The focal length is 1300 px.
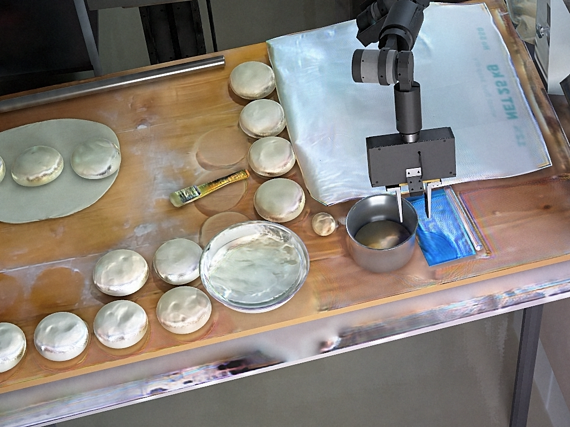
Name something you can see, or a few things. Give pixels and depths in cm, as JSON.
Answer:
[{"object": "flattened dough ball", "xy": [176, 254], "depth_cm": 249.4}, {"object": "metal rolling pin", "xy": [162, 72], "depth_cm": 282.3}, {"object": "yellow brush", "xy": [178, 195], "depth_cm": 261.3}, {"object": "steel flour bowl", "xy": [273, 266], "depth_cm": 246.6}, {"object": "metal container", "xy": [390, 244], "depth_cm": 249.0}]

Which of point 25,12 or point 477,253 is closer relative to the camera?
point 477,253

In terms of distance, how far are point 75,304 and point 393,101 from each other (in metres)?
0.77

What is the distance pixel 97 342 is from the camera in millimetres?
2419

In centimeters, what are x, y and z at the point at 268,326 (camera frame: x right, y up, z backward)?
(-3.2, -21.1, -243.3)

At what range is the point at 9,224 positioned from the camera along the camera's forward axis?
261.4 centimetres

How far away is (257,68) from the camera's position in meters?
2.79

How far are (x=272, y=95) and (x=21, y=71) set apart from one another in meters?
1.30

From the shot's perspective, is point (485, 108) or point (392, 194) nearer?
point (392, 194)

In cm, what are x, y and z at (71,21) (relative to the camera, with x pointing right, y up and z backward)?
(-64.9, 58.3, -396.0)

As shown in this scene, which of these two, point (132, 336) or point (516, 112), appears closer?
point (132, 336)

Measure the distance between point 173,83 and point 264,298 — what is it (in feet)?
2.13

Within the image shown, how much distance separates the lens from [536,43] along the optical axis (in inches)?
108.12

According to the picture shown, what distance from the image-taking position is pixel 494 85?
2.71 m

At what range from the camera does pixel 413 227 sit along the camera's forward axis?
8.121 feet

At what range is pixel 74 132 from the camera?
2756 millimetres

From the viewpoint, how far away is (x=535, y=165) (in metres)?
2.59

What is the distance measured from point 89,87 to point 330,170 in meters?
0.59
